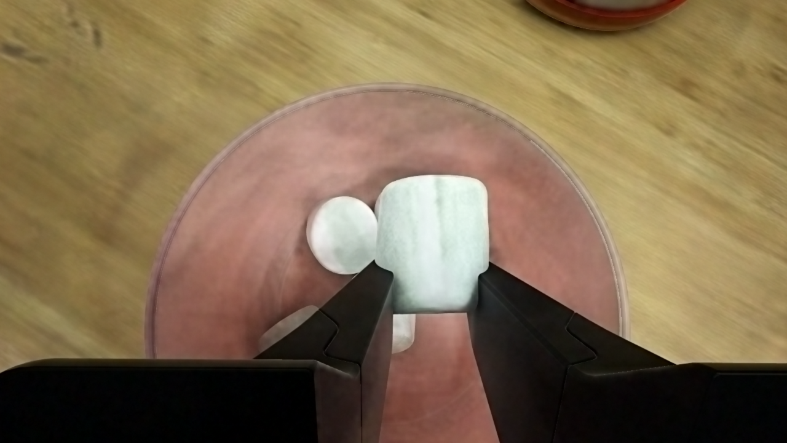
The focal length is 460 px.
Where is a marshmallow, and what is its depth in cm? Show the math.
Location: (437, 235)
Opposite edges: (430, 174), (432, 313)
Apparent size = √((432 − 430)² + (313 − 174)²) = 139 px
Real size ≈ 2.9 cm
Distance from the camera = focal length × real size ÷ apparent size = 460 × 2.9 ÷ 139 = 9.6 cm
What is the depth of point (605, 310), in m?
0.129
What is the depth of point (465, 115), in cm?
13.7
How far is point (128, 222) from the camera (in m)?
0.213
